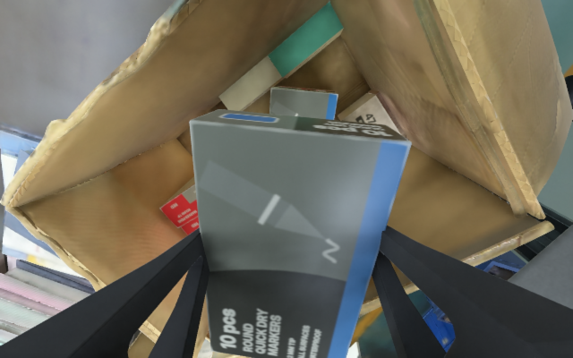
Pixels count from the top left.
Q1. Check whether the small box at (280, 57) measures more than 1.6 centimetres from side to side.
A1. yes

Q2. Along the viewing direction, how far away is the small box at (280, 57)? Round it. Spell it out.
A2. thirty centimetres

